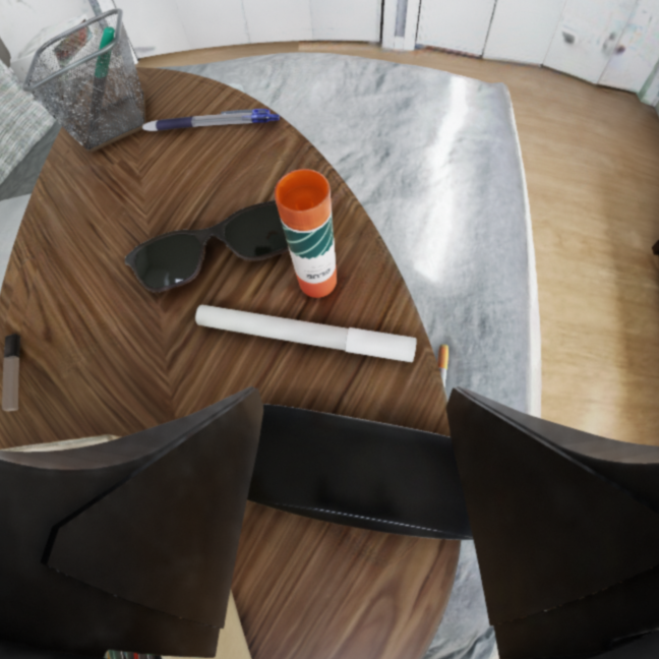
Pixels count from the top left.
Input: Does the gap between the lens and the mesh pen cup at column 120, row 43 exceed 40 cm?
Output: Nope
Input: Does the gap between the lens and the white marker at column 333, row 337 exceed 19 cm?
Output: Yep
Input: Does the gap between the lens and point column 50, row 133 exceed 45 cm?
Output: Yep
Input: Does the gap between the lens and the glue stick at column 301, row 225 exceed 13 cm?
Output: Yep
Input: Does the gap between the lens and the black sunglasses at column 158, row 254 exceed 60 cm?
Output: Nope
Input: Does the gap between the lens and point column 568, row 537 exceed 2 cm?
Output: Yep
